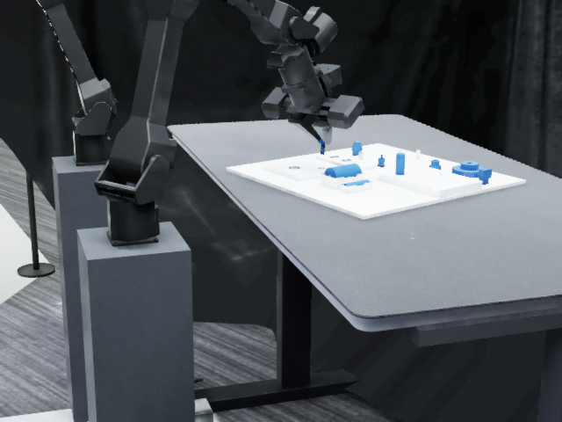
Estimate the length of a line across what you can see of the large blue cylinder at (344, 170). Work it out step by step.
True span ≈ 6.4 cm
Edges: (325, 174), (360, 168)
Span in pixels = √((360 - 325)² + (174 - 168)²) = 36 px
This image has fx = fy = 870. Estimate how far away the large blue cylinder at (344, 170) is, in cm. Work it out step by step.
Depth = focal length · true span / span in pixels = 870 · 6.4 / 36 = 154.7 cm
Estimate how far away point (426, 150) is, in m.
1.80
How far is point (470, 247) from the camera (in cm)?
120.2
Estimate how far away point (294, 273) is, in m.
2.21
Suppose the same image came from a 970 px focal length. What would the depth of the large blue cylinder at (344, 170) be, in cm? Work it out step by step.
Depth = focal length · true span / span in pixels = 970 · 6.4 / 36 = 172.4 cm
